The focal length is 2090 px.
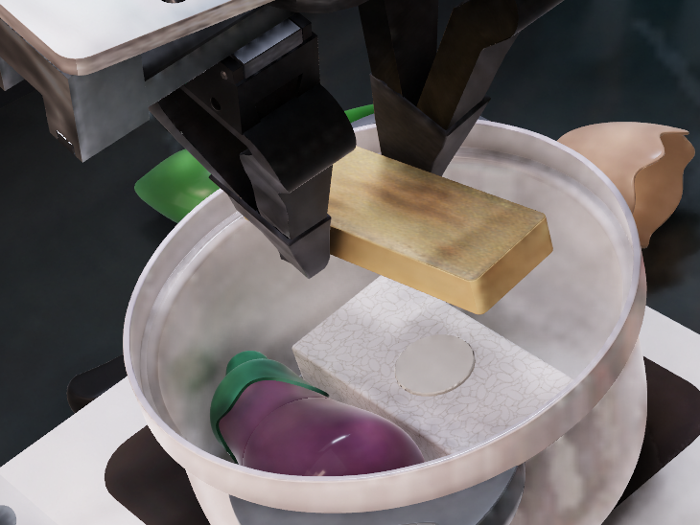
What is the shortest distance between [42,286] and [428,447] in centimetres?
20.5

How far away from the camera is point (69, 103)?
35.7cm

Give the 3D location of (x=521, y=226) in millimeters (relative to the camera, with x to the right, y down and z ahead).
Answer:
(36, -8, 442)

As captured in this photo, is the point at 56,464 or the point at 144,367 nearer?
the point at 144,367

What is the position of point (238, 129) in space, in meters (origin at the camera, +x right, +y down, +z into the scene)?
(-0.021, -0.025, 0.391)

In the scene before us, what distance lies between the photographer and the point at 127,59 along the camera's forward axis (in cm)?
35.9

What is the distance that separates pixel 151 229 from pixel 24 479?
0.460 feet

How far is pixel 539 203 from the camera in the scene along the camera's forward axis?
0.492 m

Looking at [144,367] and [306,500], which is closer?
[306,500]

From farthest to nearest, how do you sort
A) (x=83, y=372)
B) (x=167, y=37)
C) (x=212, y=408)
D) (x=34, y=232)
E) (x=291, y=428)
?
(x=34, y=232)
(x=83, y=372)
(x=212, y=408)
(x=291, y=428)
(x=167, y=37)

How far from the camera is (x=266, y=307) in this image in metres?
0.515

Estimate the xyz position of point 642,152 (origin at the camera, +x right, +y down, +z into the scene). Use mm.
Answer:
(79, -30, 564)

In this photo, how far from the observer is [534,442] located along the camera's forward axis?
1.377ft

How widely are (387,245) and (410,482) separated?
58mm

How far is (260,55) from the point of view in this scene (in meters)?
0.381

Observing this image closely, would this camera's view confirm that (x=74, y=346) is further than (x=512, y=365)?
Yes

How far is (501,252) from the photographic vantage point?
43.6 centimetres

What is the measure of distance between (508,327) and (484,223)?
77mm

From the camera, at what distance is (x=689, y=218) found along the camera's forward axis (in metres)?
0.592

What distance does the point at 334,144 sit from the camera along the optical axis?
0.397 meters

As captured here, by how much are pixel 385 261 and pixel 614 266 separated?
0.056 m

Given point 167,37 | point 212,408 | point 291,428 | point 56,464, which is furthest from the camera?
point 56,464
